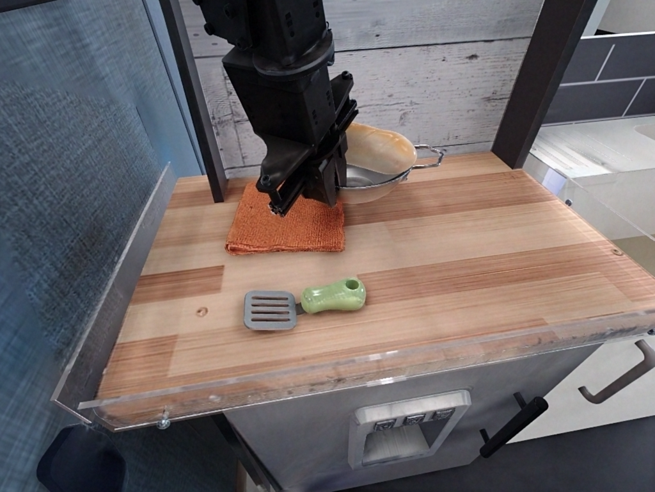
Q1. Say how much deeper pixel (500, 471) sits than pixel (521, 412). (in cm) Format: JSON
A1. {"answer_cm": 26.1}

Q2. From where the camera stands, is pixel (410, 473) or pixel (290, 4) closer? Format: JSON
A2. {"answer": "pixel (290, 4)"}

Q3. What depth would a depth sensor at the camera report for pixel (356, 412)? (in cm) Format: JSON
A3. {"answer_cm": 28.7}

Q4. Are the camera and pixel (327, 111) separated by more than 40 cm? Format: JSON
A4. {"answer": false}

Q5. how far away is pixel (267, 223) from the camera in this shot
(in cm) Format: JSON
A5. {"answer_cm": 28.4}

